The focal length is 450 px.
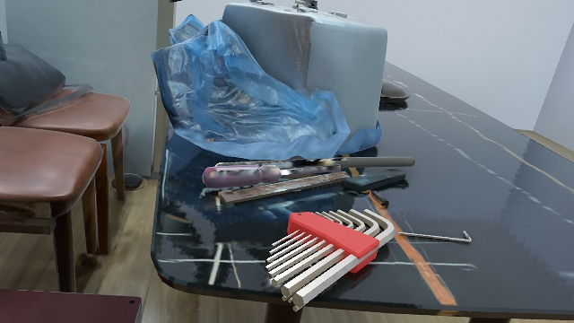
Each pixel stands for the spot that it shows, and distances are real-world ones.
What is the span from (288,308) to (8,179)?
80.8 centimetres

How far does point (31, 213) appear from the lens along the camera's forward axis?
1.036 m

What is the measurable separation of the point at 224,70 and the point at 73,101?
1.307 meters

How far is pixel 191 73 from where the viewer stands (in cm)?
63.3

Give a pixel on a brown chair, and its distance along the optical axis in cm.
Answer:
(48, 190), 107.5 cm

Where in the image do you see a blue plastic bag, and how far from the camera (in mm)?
[203, 110], 610 mm

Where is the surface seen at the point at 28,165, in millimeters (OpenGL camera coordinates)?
(-673, -10, -1170)

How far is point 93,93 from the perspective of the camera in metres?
1.836

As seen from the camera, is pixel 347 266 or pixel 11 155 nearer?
pixel 347 266

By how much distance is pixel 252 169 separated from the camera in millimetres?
545

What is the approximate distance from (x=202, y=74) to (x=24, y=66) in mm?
1393

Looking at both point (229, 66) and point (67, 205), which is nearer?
point (229, 66)

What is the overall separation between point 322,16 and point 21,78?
54.78 inches

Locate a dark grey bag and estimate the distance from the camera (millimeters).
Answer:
(33, 79), 1656 millimeters

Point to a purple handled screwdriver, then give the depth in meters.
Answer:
[228, 176], 0.525 meters

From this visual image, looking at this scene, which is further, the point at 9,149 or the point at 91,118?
the point at 91,118

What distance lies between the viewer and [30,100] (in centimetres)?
152.7

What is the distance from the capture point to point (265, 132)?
1.947ft

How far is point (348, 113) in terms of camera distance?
0.692m

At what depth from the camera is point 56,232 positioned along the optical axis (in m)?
1.108

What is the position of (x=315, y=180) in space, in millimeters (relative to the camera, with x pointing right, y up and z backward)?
(37, -25, -589)
